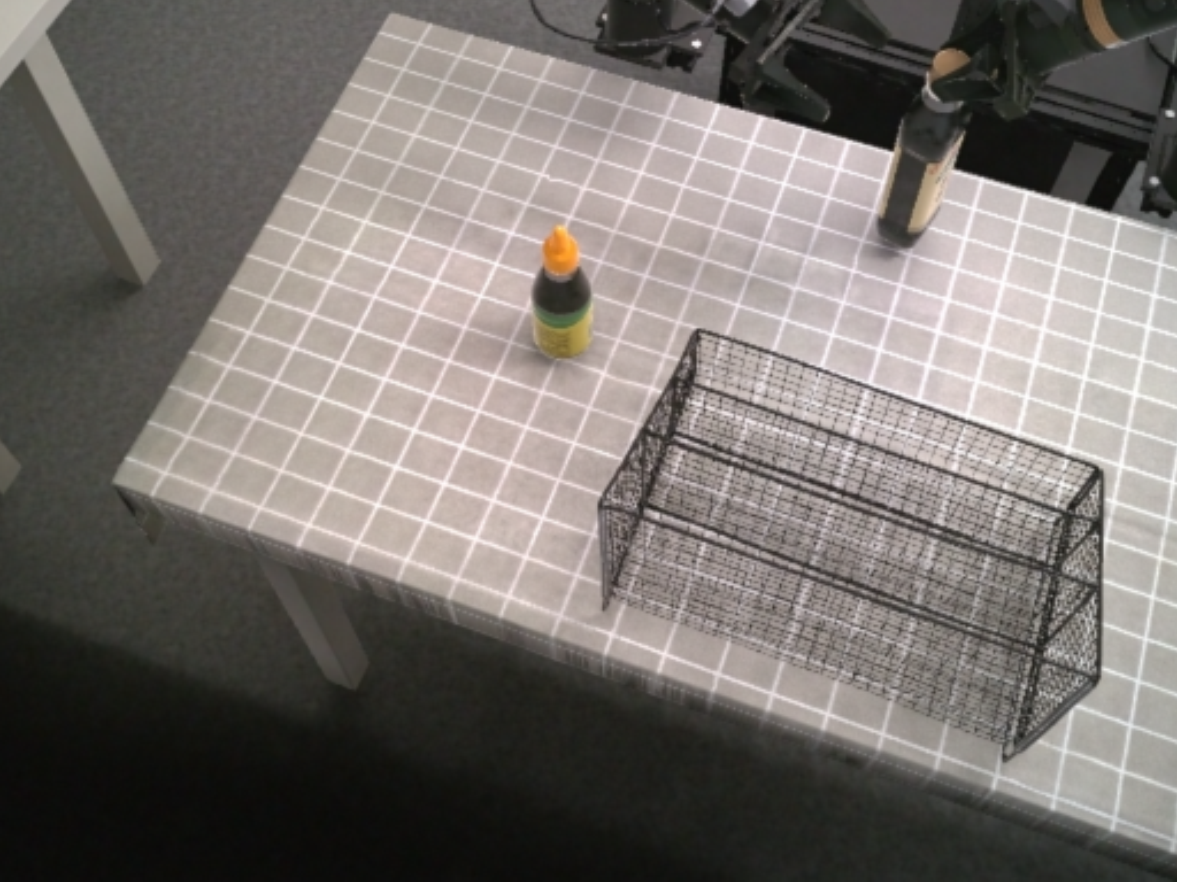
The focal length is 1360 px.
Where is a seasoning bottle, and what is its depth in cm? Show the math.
Location: (562, 334)
Endpoints: (531, 311), (593, 311)
Size in pixels = 593 − 531 = 62 px
Real size ≈ 5.6 cm
Depth = focal length × real size ÷ size in pixels = 1360 × 5.6 ÷ 62 = 122.8 cm
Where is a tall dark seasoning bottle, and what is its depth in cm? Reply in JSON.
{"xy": [932, 120], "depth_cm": 116.6}
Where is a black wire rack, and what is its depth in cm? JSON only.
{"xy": [1049, 717], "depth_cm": 97.5}
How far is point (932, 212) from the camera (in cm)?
129.6
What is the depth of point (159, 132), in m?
2.332
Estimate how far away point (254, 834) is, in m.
1.753
